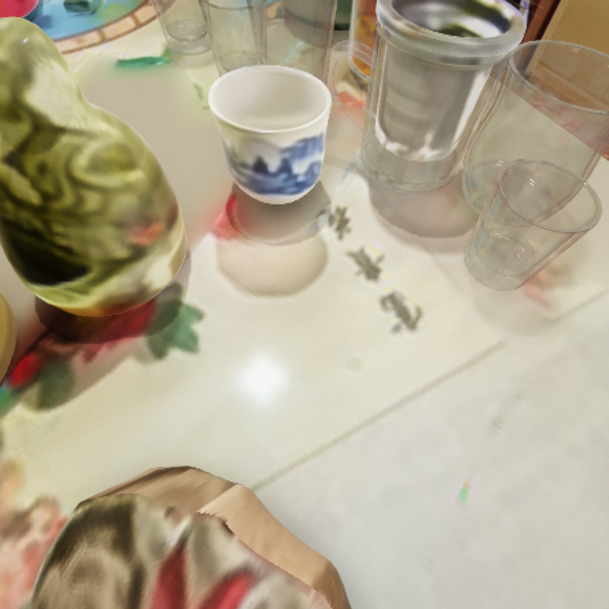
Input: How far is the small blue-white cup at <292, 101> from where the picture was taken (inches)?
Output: 8.3 inches
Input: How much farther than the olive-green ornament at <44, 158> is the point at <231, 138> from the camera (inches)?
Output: 1.9 inches
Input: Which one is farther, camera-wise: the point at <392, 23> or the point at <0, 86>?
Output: the point at <392, 23>
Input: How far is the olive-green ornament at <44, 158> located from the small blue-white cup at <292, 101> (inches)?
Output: 5.3 inches
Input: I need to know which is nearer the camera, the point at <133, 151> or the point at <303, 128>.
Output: the point at <133, 151>
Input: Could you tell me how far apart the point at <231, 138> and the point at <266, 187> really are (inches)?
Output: 1.2 inches
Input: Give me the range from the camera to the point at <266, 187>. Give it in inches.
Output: 7.9 inches
